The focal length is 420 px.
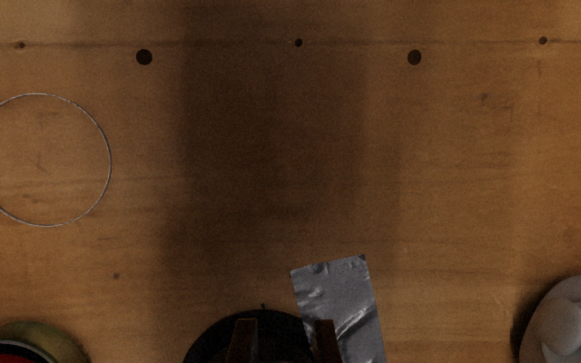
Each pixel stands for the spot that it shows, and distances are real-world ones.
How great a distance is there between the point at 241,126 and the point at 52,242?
0.445 ft

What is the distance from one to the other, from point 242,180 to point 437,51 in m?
0.140

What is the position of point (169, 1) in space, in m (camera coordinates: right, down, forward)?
(-0.070, -0.103, 0.239)

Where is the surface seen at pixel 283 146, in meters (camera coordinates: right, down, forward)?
(-0.004, -0.021, 0.252)

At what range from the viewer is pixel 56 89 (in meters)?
0.243

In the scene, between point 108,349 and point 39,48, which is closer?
point 39,48

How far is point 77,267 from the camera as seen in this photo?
0.256 meters

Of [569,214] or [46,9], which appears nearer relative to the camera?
[46,9]

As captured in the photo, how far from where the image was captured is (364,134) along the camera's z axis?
0.830ft

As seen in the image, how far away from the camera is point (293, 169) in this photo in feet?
0.833

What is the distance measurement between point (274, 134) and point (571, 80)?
0.603 feet

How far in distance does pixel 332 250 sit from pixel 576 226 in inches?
6.14

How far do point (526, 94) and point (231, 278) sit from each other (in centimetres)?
21.3

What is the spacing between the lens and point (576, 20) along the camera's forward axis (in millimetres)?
249

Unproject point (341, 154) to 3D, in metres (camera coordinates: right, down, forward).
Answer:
(0.031, -0.016, 0.254)

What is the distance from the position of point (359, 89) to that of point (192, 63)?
0.328 ft

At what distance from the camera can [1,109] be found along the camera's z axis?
24.3 cm

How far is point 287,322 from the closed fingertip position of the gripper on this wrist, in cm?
11.0

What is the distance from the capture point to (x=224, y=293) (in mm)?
262

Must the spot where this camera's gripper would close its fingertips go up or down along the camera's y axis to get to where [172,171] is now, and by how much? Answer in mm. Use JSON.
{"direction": "up", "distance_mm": 65}

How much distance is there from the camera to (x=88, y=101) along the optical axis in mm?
244

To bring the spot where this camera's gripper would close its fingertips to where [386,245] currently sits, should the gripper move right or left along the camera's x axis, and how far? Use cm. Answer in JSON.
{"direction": "right", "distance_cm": 6.2}

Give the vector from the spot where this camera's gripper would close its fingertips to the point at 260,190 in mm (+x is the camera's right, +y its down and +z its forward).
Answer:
(-16, -54, 102)

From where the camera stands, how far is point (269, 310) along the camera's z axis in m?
0.262
